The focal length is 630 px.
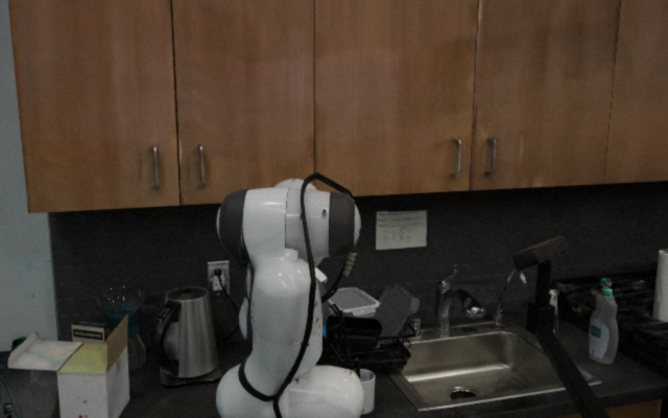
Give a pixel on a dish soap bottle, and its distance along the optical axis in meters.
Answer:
(606, 342), 1.817 meters

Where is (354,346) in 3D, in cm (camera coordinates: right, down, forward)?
(5.5, 37.2, 169.8)

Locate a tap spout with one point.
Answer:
[472, 309]

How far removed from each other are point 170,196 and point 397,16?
737 millimetres

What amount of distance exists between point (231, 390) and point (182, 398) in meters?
0.658

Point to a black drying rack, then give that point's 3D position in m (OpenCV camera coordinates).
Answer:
(396, 355), at (0.181, 0.426, 1.824)

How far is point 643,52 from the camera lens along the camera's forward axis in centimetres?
185.5

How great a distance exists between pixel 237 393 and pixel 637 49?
5.048ft

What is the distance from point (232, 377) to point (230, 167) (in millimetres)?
652

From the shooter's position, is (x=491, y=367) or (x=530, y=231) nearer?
(x=491, y=367)

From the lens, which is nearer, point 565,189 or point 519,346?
point 519,346

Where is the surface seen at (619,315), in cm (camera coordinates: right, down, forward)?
(94.6, 35.1, 207.9)

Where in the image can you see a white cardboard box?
(103, 385)

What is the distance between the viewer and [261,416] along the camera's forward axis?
102.9 centimetres

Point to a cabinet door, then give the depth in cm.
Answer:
(120, 50), 144.3 cm

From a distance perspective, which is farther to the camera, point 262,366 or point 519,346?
point 519,346

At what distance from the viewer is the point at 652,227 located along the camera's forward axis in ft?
7.785

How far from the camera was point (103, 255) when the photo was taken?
1.815 m

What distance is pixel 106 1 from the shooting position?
1.415m

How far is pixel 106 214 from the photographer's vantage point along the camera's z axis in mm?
1795

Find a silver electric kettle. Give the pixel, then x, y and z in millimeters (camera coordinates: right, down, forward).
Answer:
(184, 357), at (-402, 399, 1683)

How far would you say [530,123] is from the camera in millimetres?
1793

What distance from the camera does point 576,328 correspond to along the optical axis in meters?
2.100
